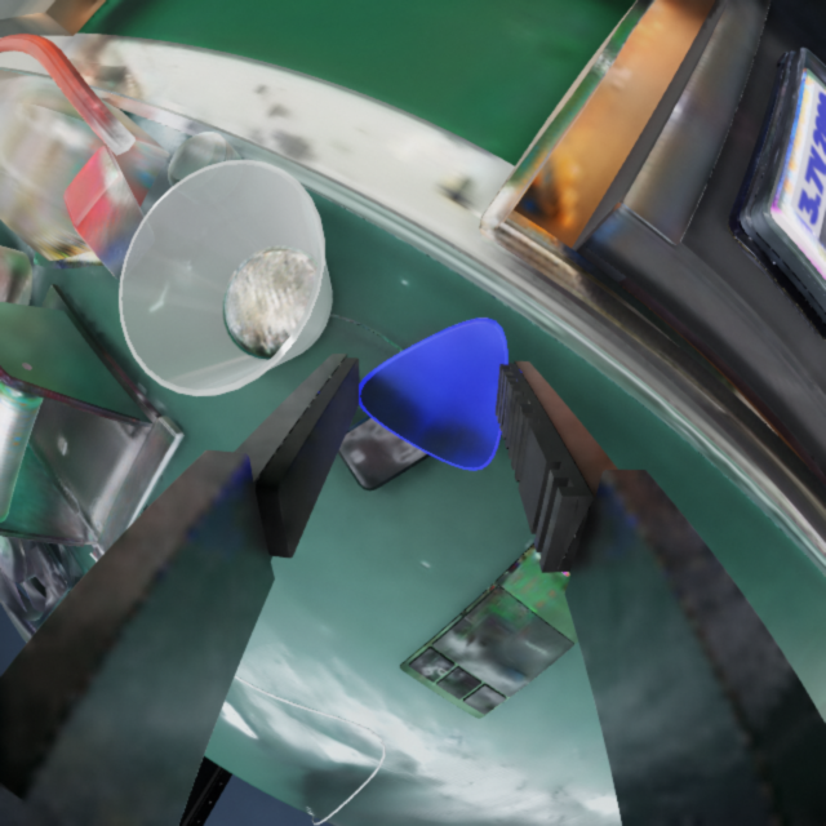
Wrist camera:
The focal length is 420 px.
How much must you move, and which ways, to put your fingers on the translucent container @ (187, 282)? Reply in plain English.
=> 0.096 metres left, 0.023 metres up and 0.055 metres forward to get there.
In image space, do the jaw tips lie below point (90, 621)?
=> No.
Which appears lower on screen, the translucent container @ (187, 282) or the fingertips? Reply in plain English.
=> In the image, the fingertips appear lower than the translucent container @ (187, 282).
